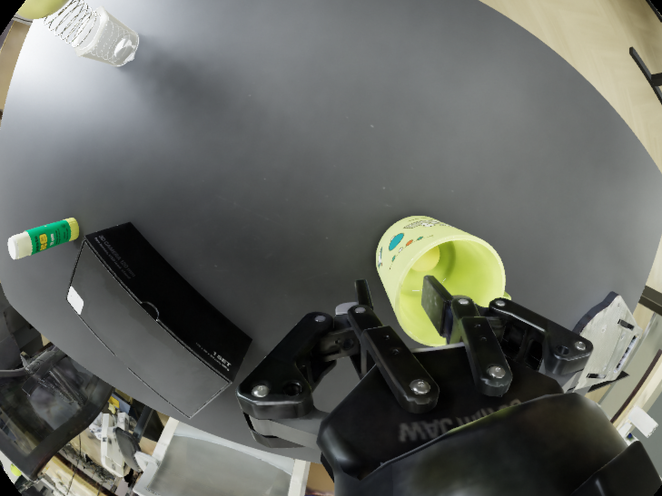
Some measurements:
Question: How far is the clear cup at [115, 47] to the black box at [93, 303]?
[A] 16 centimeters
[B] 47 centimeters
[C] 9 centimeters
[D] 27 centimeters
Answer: D

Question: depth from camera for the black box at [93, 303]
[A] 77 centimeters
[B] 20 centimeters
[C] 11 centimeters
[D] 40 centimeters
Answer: B

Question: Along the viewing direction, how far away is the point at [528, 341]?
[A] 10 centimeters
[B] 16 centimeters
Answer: A

